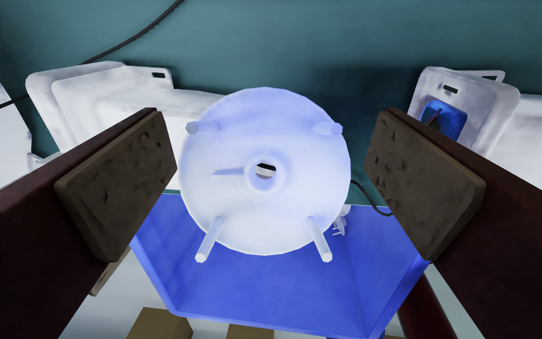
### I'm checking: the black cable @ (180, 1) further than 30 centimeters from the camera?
No.

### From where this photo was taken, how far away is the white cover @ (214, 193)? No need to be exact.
Around 0.11 meters.

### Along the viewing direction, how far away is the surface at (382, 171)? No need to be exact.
Around 0.07 meters.

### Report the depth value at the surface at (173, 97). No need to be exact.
Around 0.13 meters.

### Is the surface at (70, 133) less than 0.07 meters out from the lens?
No.

